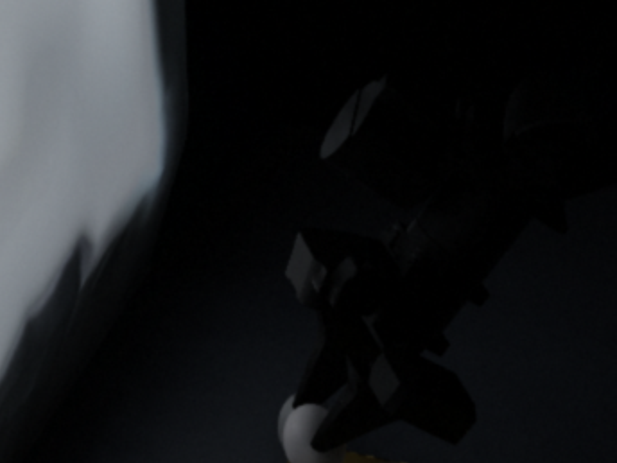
Q: What depth does the camera see the white egg at (307,422) at?
A: Close to 1.14 meters.
Q: What depth does the camera see the surface at (555,298) at?
A: Close to 1.39 meters.
Q: What depth does the camera see the surface at (399,112) at?
A: Close to 1.07 meters.
Q: What depth does the camera see the surface at (329,167) at?
A: Close to 1.56 meters.
Q: What depth does the camera see the surface at (180,347) at?
A: Close to 1.36 meters.
Q: What depth does the camera see the surface at (348,282) at?
A: Close to 1.06 meters.
